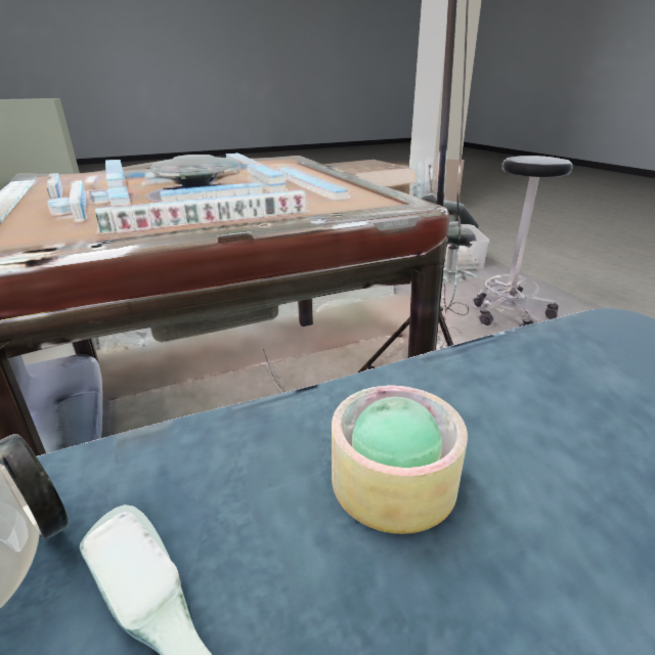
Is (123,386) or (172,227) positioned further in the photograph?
(123,386)

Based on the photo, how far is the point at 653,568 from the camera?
25.9 centimetres

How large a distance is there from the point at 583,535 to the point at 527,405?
0.128 meters

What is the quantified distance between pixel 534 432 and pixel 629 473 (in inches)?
2.62

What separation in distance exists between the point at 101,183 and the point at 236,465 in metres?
1.278

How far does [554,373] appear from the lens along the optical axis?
433 mm

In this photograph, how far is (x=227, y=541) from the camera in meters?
0.276

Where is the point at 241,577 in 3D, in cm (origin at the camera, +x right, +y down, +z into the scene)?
(-4.9, 14.2, 25.6)

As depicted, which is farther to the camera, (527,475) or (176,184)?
(176,184)

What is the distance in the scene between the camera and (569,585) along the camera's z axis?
250 mm

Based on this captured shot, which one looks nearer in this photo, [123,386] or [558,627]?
[558,627]

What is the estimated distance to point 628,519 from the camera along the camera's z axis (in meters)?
0.288

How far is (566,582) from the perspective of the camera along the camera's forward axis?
0.252 m

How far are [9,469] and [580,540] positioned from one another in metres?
0.330

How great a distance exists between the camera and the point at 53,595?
248mm

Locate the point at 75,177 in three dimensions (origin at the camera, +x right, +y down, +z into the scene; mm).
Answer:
(-798, -474, 1422)

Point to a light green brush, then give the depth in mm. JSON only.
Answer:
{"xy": [117, 551], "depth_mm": 248}

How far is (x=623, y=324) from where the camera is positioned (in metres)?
0.516
